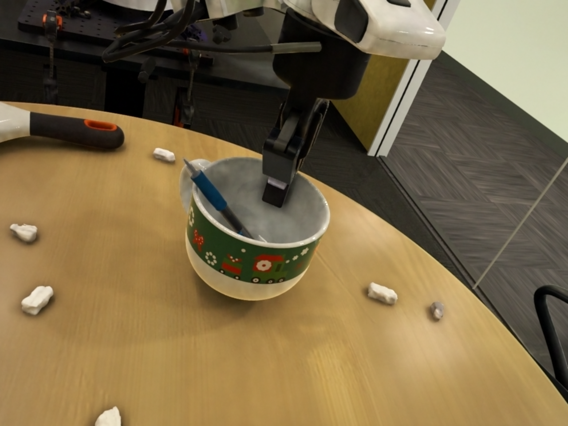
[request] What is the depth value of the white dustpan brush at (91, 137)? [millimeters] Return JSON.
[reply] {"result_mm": 553}
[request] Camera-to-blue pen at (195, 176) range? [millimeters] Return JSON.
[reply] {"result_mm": 374}
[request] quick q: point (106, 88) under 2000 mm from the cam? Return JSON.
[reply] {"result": true}
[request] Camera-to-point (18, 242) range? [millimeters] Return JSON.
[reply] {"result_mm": 423}
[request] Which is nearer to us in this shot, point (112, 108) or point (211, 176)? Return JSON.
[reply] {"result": "point (211, 176)"}
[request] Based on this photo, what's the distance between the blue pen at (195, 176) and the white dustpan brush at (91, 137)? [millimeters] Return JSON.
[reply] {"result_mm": 244}
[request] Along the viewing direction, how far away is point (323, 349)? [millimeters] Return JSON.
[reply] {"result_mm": 425}
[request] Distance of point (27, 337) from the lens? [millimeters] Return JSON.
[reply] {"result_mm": 353}
